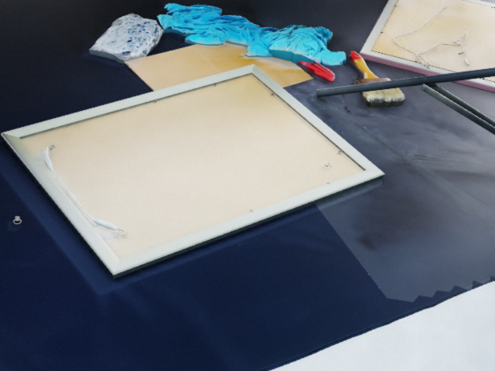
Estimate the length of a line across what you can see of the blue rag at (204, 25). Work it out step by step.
Physical size: about 25.1 cm
Edge pixels: (158, 15), (266, 39)
Apparent size = sqrt((266 - 158)^2 + (39 - 15)^2) = 111 px
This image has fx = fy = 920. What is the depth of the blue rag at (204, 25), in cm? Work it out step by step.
Depth = focal length * physical size / apparent size = 920 * 25.1 / 111 = 208.0 cm
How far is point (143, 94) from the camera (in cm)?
179.9
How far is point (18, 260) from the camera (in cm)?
144.4
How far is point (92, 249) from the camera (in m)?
1.454
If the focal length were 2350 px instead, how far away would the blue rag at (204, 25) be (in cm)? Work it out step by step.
Depth = focal length * physical size / apparent size = 2350 * 25.1 / 111 = 531.4 cm
